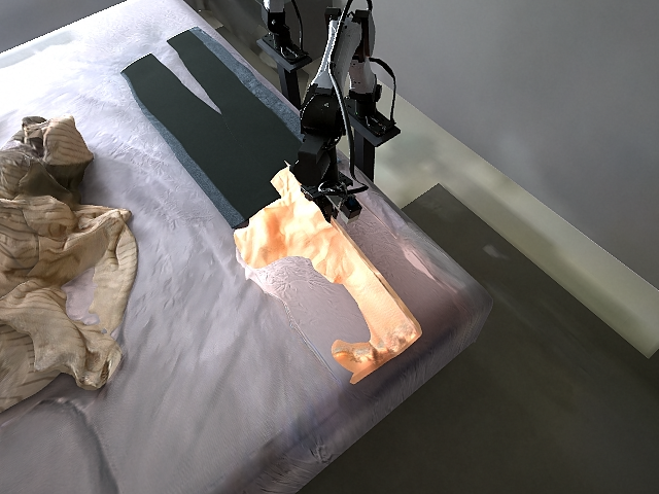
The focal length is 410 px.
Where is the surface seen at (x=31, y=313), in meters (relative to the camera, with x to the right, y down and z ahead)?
(-0.689, 0.153, 0.956)

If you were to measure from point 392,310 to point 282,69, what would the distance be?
3.402ft

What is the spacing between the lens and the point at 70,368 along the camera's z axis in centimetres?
93.0

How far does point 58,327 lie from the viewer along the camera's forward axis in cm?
96.4

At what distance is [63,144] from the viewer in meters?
1.162

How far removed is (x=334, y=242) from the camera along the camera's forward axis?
1.043 meters

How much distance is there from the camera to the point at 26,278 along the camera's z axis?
103.5 cm

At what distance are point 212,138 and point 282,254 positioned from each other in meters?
0.481

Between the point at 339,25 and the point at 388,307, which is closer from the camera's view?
the point at 339,25

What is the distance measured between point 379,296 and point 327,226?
0.742ft

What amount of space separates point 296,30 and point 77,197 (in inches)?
56.26

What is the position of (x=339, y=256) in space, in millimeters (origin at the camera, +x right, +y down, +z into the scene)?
(24, 24, 1032)

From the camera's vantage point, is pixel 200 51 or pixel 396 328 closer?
pixel 396 328

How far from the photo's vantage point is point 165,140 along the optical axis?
4.252 ft

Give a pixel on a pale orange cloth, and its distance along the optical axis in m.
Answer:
(322, 246), 1.060 m

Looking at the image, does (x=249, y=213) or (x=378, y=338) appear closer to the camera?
(x=378, y=338)

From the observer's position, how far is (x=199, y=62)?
1449mm

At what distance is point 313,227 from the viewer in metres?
1.077

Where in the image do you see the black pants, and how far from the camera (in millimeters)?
(240, 146), 1260 millimeters
